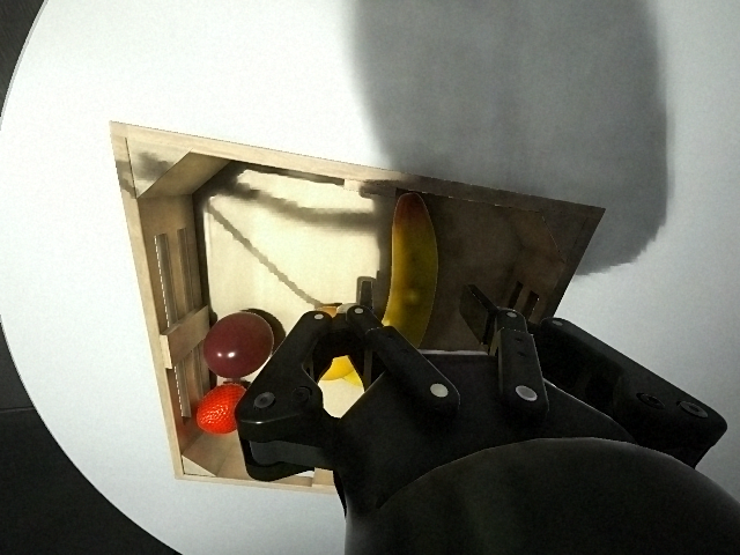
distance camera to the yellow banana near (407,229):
169 mm.
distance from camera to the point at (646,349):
248 mm.
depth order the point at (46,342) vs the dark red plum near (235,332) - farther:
The point at (46,342).
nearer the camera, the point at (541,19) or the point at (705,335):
The point at (541,19).
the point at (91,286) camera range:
225 mm.
